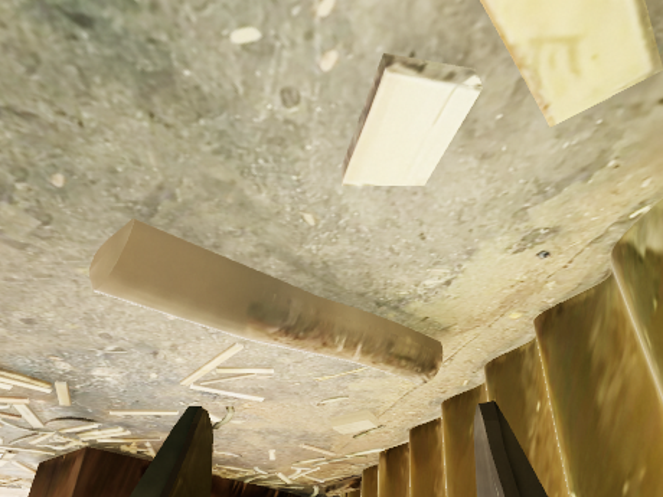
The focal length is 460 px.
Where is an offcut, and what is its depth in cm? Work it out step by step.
Pixel: (402, 130)
Edges: (390, 185), (436, 62)
Apparent size = √((436 - 390)² + (185 - 62)²) = 131 px
Physical size ≈ 4.9 cm
Depth = focal length · physical size / apparent size = 460 · 4.9 / 131 = 17.2 cm
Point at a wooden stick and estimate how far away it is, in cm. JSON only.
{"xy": [202, 288], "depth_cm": 21.3}
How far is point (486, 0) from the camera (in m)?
0.12
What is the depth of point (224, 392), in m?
0.36
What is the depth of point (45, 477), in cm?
44.9
